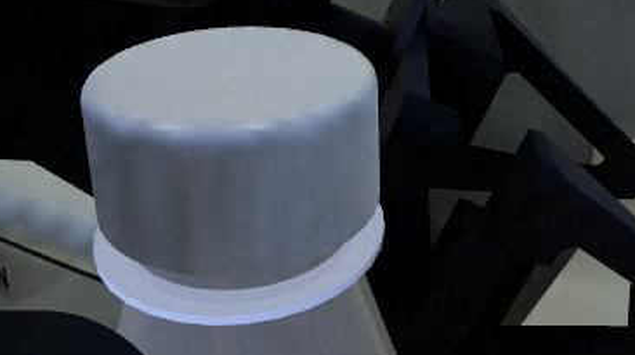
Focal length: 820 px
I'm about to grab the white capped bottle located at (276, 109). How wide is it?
roughly 2.8 centimeters

